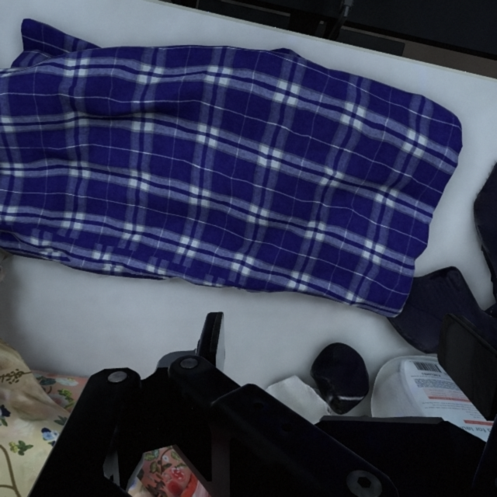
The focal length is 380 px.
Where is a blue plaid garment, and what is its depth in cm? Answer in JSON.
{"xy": [316, 198], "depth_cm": 44.7}
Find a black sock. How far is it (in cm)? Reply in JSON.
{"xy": [330, 367], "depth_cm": 48.9}
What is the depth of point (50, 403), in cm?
41.4
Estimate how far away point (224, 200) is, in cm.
44.5
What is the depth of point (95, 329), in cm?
52.1
